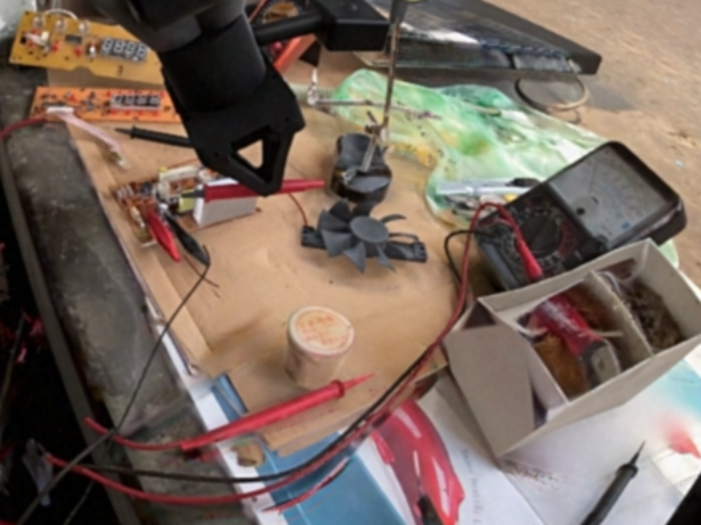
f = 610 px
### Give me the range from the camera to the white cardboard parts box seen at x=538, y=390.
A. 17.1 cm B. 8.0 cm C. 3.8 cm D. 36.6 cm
D.

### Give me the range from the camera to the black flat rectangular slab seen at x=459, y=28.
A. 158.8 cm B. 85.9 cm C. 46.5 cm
B.

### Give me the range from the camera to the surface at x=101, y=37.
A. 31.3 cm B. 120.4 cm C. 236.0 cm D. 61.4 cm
D.

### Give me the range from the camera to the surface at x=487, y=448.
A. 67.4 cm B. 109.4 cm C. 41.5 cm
C.

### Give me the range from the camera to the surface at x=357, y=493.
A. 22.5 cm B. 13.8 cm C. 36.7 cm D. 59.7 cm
C.

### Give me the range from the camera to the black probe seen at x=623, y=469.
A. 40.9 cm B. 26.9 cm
A.

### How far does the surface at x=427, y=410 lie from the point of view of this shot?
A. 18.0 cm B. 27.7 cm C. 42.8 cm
C.

